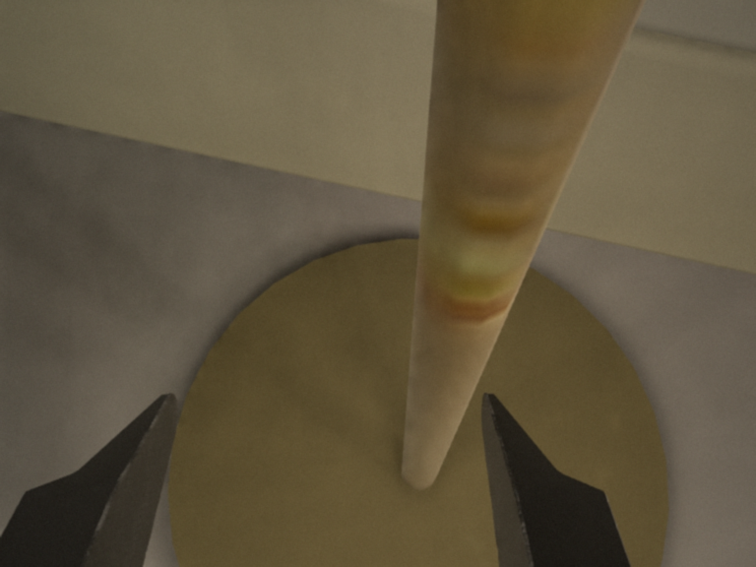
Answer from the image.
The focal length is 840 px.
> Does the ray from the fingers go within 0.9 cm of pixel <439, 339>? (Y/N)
N
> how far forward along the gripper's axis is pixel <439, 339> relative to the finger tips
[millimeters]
21 mm in the pointing direction.
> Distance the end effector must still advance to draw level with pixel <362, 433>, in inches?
That'd be 9.8 in.
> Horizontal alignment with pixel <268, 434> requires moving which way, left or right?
Left, judging by the image.
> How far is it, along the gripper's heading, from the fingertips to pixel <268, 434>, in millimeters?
Approx. 251 mm.
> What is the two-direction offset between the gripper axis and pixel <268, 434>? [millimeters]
Move the gripper 53 mm to the left and 205 mm down.
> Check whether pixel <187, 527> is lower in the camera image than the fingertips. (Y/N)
Y.
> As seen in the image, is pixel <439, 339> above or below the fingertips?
Pixel <439, 339> appears above the fingertips in the image.
